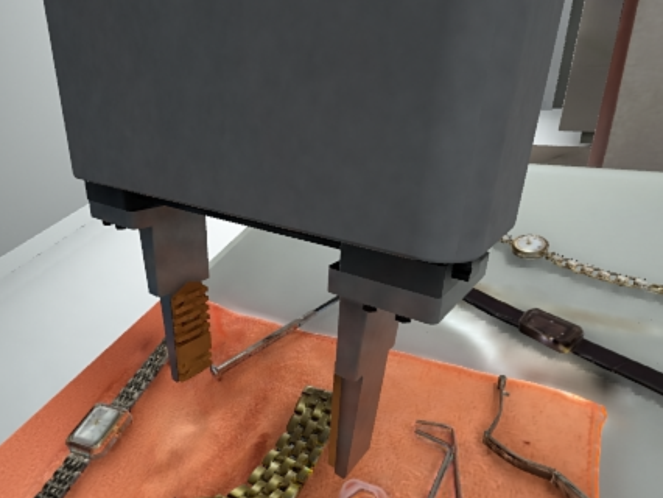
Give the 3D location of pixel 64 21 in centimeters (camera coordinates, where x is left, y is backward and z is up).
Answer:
(7.5, -12.2, 6.4)

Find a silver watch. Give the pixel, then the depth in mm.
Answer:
(89, 433), 208 mm

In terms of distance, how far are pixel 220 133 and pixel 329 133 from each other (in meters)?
0.030

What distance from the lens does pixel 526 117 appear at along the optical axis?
0.088 m

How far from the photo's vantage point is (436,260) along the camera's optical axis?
8.0 cm

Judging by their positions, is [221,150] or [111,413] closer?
[221,150]

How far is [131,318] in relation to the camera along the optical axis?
4.886 feet

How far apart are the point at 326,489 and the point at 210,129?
15.7 cm

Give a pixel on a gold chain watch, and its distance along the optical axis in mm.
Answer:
[519,249], 297 mm

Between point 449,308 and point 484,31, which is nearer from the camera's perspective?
point 484,31

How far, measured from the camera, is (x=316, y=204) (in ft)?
0.295

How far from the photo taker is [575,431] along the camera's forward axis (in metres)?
0.193

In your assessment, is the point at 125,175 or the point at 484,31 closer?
the point at 484,31

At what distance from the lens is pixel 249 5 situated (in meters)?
0.087

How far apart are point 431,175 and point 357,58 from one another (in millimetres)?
24

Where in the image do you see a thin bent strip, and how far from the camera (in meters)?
(506, 455), 0.181 meters

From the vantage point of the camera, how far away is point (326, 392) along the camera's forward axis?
20.1 centimetres

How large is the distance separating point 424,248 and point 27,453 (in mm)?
244

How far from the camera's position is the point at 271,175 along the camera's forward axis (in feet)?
0.310

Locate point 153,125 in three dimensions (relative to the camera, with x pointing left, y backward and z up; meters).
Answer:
(0.047, -0.112, 0.032)
